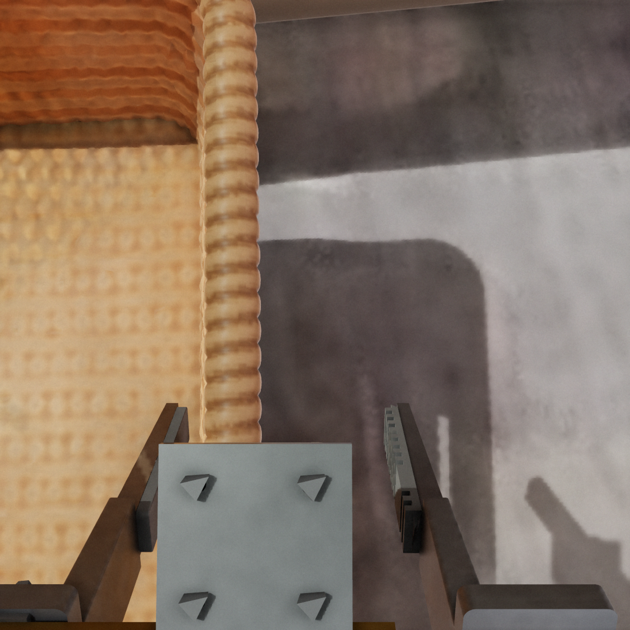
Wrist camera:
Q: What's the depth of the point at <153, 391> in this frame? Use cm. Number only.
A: 26.8
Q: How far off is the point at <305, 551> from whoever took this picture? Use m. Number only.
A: 0.100
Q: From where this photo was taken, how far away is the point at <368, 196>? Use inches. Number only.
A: 16.8
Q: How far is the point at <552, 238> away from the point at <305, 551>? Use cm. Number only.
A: 36.1
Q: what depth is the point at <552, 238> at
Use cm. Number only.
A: 42.3
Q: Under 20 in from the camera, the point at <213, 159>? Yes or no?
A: yes
